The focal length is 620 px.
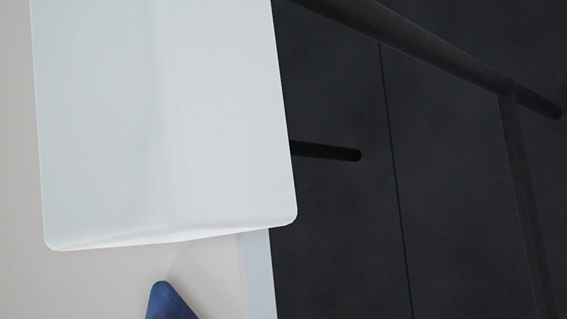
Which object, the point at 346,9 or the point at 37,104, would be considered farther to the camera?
the point at 346,9

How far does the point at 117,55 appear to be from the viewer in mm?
144

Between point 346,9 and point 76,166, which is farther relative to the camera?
point 346,9

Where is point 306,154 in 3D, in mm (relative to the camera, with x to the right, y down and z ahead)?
(32, -7, 862)

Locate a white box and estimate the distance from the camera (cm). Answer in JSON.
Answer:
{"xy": [197, 94], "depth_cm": 14.6}

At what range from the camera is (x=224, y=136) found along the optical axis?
0.151 meters

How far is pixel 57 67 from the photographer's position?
15.7 centimetres

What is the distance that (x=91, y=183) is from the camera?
147 millimetres

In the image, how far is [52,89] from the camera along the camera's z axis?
158mm

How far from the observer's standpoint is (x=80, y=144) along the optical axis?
15.0 centimetres

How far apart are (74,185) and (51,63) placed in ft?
0.109

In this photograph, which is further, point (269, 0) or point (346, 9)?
point (346, 9)

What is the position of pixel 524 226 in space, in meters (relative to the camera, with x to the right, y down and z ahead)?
(0.235, 0.065, 0.612)

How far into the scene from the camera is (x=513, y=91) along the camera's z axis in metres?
0.630

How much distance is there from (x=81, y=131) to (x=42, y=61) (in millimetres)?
26

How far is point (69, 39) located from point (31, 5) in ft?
0.067

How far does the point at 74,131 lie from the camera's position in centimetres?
15.2

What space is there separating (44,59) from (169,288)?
3.21 inches
